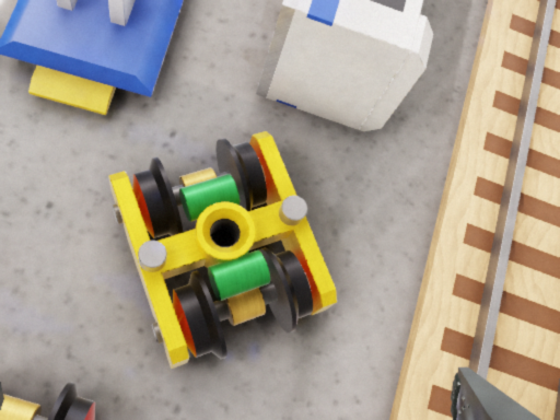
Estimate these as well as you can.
Q: What's the depth to the bogie at <202, 194>?
(A) 40.5 cm
(B) 21.0 cm
A: (B)
Q: distance from the bogie at <202, 194> to the point at <308, 418>?
(A) 8.9 cm
(B) 12.9 cm
A: (A)
Q: Camera-to-point at <61, 104> range?
(A) 24.6 cm
(B) 47.2 cm
A: (A)
Q: Given the point at <465, 258> and the point at <201, 321>, return the one farther from the camera.
(A) the point at <465, 258>
(B) the point at <201, 321>
A: (A)
Q: Tell which is farther away: the point at <494, 395> or the point at <172, 147>.
(A) the point at <172, 147>
(B) the point at <494, 395>
A: (A)
